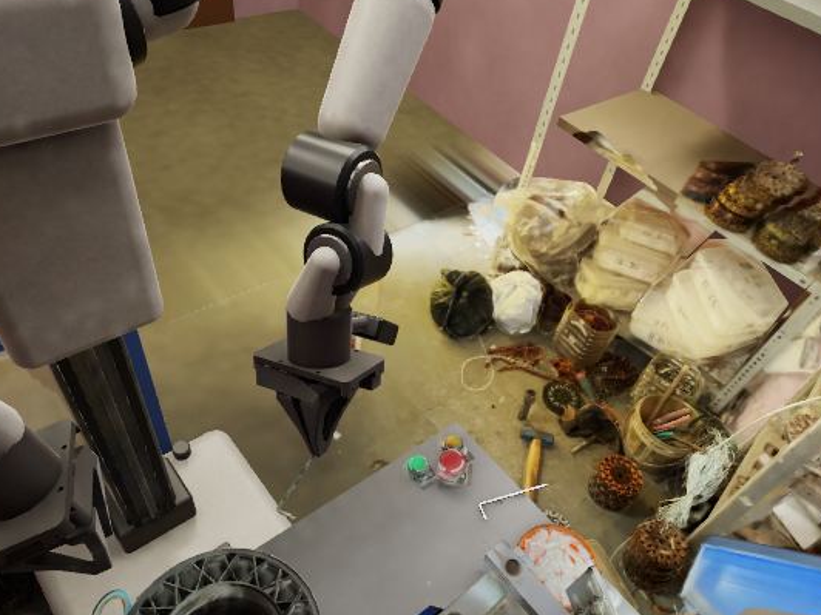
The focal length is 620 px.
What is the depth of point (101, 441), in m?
0.998
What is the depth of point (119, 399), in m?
0.985
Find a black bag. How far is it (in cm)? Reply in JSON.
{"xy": [460, 315], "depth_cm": 205.8}
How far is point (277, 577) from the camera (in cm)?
54.8
